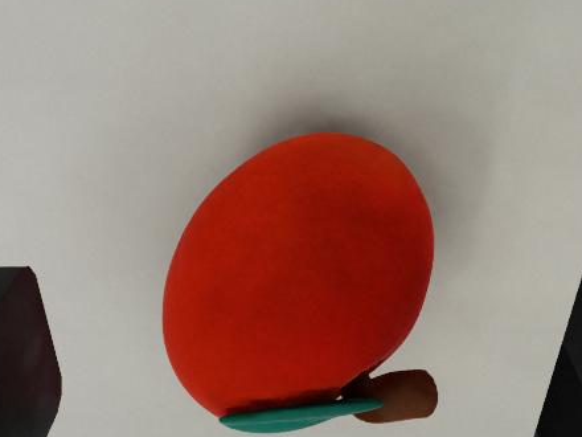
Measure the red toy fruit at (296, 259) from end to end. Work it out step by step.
True span ≈ 7.1 cm
Edge pixels: (294, 137), (301, 428)
Apparent span = sqrt((301 - 294)^2 + (428 - 137)^2) = 291 px
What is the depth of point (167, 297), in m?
0.164
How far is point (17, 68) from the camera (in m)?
0.186
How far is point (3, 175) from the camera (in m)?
0.202
